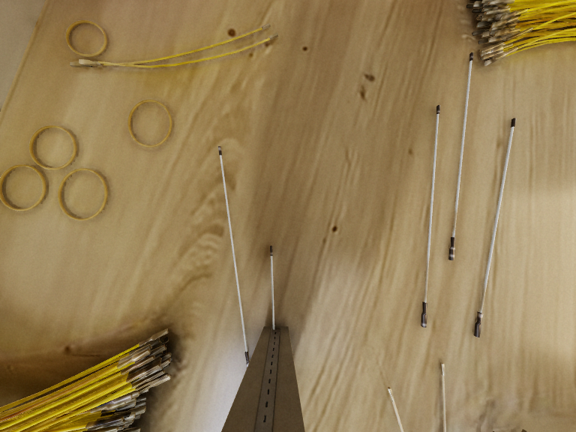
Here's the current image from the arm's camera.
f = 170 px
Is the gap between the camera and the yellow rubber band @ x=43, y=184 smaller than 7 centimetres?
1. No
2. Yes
1.
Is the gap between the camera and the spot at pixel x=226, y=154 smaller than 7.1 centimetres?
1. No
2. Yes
1.
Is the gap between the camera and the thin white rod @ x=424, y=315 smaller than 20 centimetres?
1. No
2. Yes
2.
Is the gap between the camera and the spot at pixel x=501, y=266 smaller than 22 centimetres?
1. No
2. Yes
2.
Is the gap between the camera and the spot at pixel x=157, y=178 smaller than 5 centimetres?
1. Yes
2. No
2.
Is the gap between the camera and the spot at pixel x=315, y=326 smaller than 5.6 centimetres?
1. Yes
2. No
2.
